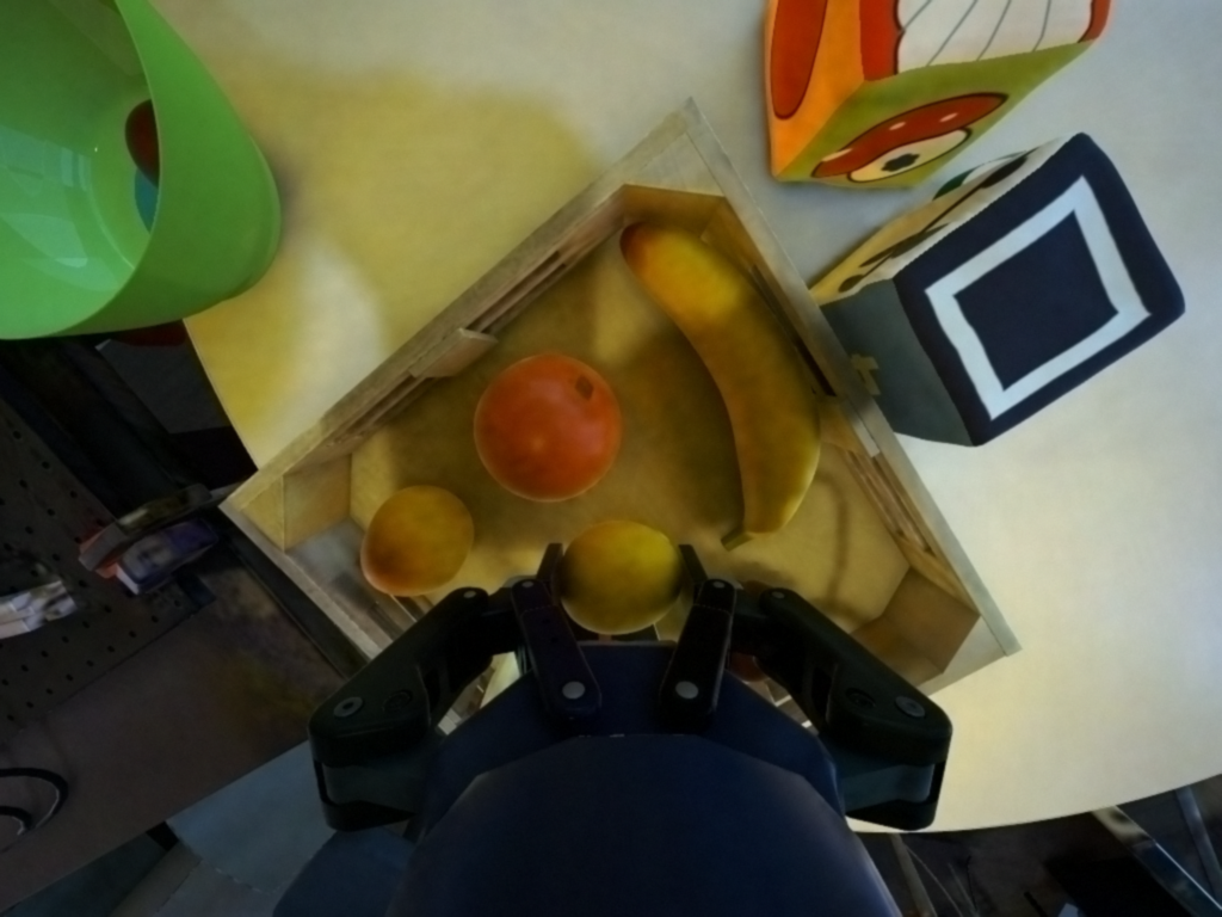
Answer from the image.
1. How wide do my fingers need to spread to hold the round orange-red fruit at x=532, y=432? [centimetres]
The width of the round orange-red fruit at x=532, y=432 is 6.7 centimetres.
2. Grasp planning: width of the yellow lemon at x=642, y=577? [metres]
A grasp on the yellow lemon at x=642, y=577 requires a jaw opening of about 0.052 metres.
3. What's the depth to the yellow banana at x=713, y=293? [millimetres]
The yellow banana at x=713, y=293 sits 174 millimetres from the camera.
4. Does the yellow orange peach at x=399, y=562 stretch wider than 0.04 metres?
yes
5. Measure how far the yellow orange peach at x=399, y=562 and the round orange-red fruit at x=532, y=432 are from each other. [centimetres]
Measured in 3D, the distance from the yellow orange peach at x=399, y=562 to the round orange-red fruit at x=532, y=432 is 9.7 centimetres.
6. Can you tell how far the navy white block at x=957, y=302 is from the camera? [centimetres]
The camera is separated from the navy white block at x=957, y=302 by 13.5 centimetres.
